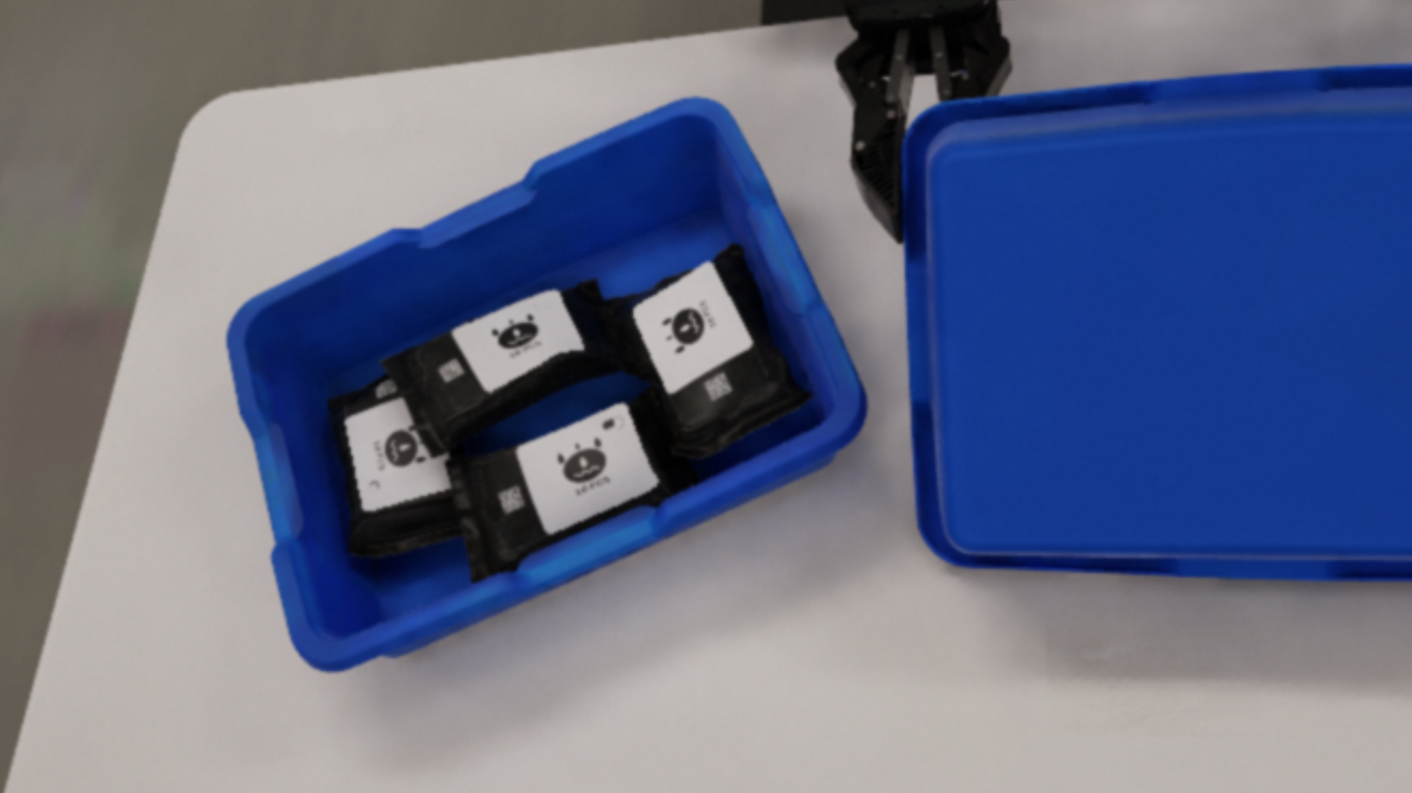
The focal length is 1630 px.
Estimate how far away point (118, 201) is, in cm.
216.7
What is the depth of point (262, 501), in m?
0.970
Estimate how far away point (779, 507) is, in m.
0.881
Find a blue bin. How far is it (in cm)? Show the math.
Location: (1314, 424)
Opposite edges: (1263, 70), (1263, 578)
Apparent span = 578 - 70 = 508 px
Real span ≈ 24.3 cm
Distance = focal length · real span / apparent span = 1630 · 24.3 / 508 = 78.0 cm
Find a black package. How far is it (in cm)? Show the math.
Location: (542, 355)
Opposite edges: (407, 408), (613, 321)
Apparent span = √((613 - 407)² + (408 - 321)²) = 224 px
Real span ≈ 12.9 cm
Distance = focal length · real span / apparent span = 1630 · 12.9 / 224 = 93.9 cm
